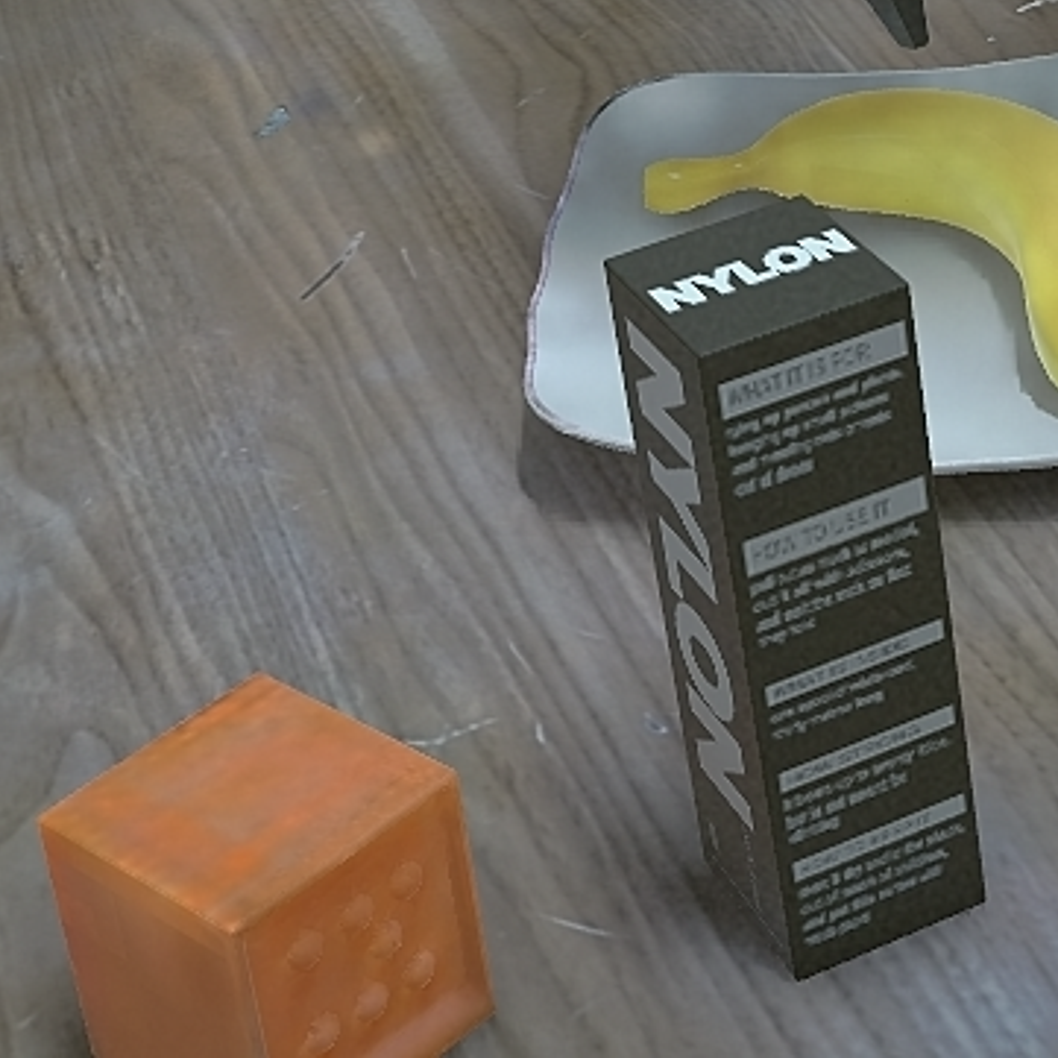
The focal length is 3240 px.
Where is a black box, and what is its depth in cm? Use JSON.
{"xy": [792, 508], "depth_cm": 55.8}
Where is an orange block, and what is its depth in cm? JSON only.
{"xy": [309, 936], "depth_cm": 55.6}
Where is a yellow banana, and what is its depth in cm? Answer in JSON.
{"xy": [951, 174], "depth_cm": 81.5}
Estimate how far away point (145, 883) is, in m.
0.554
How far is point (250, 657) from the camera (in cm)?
71.0
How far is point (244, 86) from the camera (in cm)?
98.5
